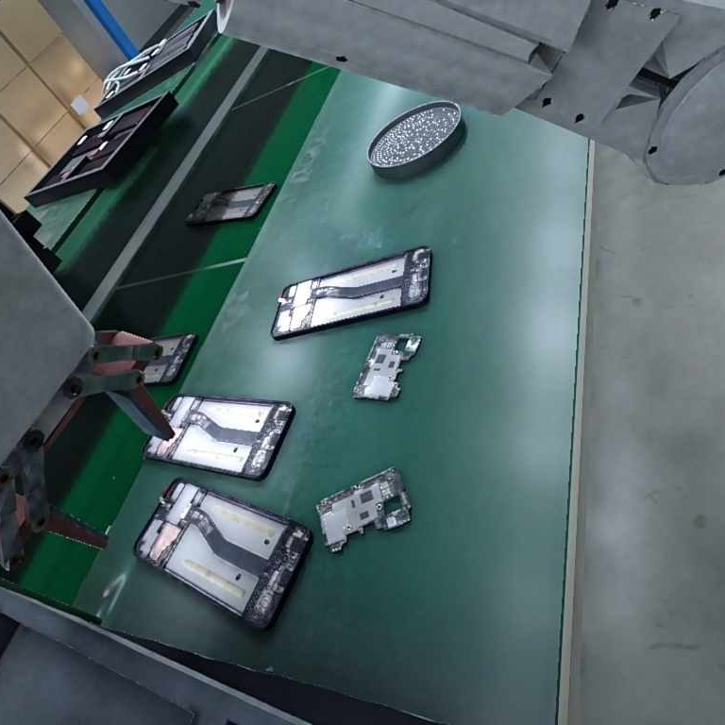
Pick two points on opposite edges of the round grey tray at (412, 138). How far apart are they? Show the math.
Physical size ≈ 11.5 cm
Opposite edges: (370, 163), (463, 117)
Size in the image = √((463 − 370)² + (163 − 117)²) = 104 px
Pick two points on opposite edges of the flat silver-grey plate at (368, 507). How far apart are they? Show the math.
Physical size ≈ 6.7 cm
Opposite edges: (321, 527), (406, 492)
Size in the image = √((406 − 321)² + (527 − 492)²) = 92 px
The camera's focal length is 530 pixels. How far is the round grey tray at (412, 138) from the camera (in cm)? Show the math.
Depth = focal length × physical size ÷ size in the image = 530 × 11.5 ÷ 104 = 58.6 cm
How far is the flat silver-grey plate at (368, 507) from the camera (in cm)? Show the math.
Depth = focal length × physical size ÷ size in the image = 530 × 6.7 ÷ 92 = 38.6 cm
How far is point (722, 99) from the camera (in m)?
0.187
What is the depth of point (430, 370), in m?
0.425
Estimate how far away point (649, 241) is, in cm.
130.3
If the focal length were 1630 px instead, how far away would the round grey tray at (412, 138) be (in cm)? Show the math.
Depth = focal length × physical size ÷ size in the image = 1630 × 11.5 ÷ 104 = 180.2 cm
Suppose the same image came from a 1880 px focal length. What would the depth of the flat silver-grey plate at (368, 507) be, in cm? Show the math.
Depth = focal length × physical size ÷ size in the image = 1880 × 6.7 ÷ 92 = 136.9 cm
